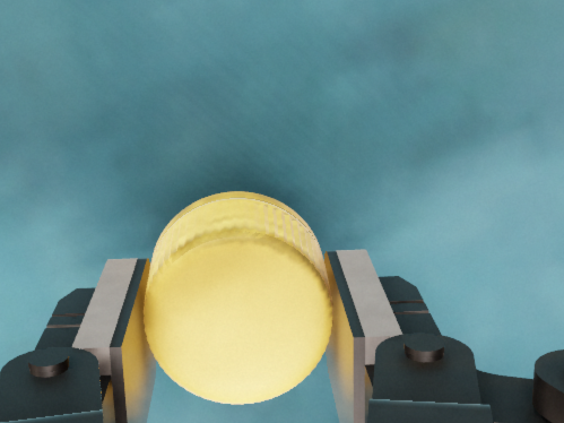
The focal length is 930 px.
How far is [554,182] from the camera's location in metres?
0.175

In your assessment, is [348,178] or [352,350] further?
[348,178]

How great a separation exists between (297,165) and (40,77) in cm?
5.1

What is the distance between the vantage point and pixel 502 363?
190 millimetres

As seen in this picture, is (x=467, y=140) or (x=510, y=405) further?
(x=467, y=140)

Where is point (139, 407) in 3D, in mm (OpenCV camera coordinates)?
(-21, 29, 139)

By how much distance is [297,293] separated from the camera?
0.472 ft

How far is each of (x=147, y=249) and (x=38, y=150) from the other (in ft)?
0.093

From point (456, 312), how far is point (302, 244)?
2.04 inches

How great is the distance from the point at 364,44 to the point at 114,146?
5.1 cm

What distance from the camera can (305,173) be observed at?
0.176 metres

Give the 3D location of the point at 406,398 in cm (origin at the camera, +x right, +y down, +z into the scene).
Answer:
(1.4, 2.1, 10.6)

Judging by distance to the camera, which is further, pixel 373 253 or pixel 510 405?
pixel 373 253

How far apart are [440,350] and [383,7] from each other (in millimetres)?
72

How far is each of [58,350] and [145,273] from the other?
0.118ft

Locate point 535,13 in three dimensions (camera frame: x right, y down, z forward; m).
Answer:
(0.044, -0.034, 0.163)

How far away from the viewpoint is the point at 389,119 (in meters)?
0.172

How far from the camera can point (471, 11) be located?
0.163 metres

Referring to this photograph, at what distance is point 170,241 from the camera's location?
0.150 meters

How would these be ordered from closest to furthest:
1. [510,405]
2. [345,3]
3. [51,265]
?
1. [510,405]
2. [345,3]
3. [51,265]

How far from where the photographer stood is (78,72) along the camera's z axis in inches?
6.73

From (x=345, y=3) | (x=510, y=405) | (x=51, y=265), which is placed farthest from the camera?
(x=51, y=265)

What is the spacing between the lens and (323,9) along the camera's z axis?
0.540 ft
